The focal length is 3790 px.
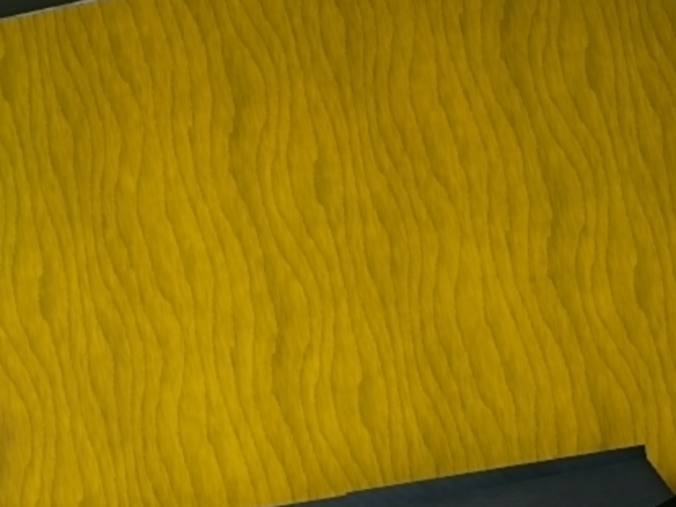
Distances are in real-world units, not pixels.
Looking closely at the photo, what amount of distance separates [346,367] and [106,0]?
125 millimetres

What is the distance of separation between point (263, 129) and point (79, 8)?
0.206 feet

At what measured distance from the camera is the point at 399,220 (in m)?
1.040

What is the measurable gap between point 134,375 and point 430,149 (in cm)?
10.3

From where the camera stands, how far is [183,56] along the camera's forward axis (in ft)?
3.461

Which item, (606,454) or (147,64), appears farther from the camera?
(147,64)

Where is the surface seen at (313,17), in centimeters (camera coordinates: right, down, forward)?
(-0.7, -6.6, 105.8)

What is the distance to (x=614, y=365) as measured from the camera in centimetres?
102.8

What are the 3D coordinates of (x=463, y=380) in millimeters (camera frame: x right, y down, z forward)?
(34, 34, 1027)

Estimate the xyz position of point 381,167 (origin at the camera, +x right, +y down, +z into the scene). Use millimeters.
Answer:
(12, -24, 1045)

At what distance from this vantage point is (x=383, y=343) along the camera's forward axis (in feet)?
3.380

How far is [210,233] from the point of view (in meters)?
1.040

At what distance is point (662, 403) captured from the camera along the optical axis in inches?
40.34

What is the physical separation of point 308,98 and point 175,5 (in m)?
0.046

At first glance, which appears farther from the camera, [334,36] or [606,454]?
[334,36]

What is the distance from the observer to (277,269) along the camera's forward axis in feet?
3.401

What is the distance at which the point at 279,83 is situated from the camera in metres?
1.052

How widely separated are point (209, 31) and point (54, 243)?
0.074 metres

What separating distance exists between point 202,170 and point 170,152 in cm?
1.0

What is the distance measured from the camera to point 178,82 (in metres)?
1.053
